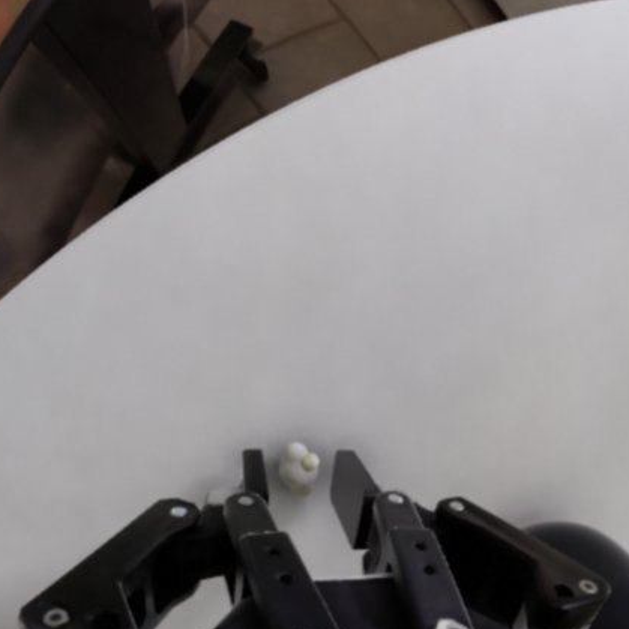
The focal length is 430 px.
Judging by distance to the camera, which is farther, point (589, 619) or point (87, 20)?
point (87, 20)

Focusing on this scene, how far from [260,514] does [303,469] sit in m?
0.05

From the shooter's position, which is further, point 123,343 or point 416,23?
point 416,23

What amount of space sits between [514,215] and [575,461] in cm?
13.2

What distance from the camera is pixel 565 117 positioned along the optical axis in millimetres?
180

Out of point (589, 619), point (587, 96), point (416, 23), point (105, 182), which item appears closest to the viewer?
point (589, 619)

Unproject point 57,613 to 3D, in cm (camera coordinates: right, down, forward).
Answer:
(-4.5, 5.3, 5.4)

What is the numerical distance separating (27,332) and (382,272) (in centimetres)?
14.0

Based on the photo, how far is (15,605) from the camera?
0.15 metres

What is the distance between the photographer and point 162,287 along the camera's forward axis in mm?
152

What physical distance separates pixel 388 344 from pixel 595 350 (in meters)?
0.12

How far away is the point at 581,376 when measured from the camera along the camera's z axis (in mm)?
195

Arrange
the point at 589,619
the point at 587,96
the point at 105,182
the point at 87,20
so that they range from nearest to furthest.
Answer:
1. the point at 589,619
2. the point at 587,96
3. the point at 87,20
4. the point at 105,182

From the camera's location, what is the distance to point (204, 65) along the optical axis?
2.332 feet

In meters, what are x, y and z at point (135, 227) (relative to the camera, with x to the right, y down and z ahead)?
(-0.063, -0.034, 0.148)

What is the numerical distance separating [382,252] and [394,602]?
123 millimetres

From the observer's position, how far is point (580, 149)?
18.3 cm

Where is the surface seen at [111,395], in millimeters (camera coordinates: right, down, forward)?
(-78, 30, 152)

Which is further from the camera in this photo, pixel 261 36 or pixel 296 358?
pixel 261 36

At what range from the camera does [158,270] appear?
0.15m

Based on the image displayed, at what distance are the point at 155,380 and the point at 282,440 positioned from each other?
0.183 ft

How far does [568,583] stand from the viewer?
3.09 inches

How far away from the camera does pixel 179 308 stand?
0.505ft
